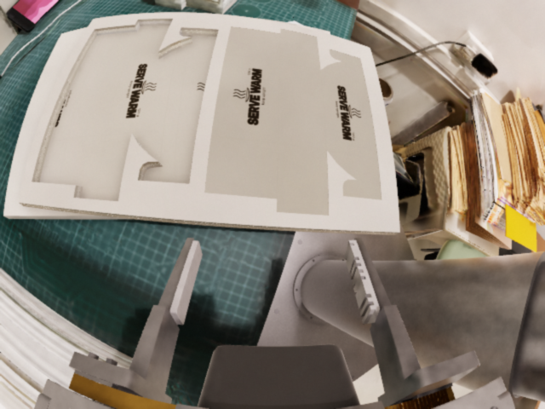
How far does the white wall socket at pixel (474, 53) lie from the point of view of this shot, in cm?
47.1 centimetres

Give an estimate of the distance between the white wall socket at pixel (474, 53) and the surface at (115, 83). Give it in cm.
89.2 centimetres

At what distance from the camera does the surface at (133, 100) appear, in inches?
8.6 inches

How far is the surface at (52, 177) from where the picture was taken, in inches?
7.2 inches

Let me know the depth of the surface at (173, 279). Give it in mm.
99 millimetres

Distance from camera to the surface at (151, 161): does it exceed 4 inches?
yes

